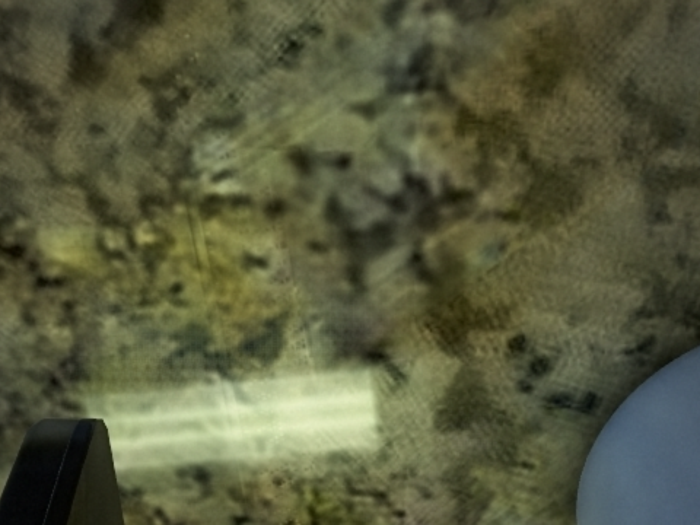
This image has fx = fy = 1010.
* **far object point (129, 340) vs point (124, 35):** point (129, 340)
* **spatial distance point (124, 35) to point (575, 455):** 11.1cm
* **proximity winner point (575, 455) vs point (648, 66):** point (648, 66)
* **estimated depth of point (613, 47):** 15.4cm
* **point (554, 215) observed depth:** 16.7cm
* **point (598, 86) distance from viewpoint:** 15.7cm
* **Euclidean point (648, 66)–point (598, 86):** 0.8cm
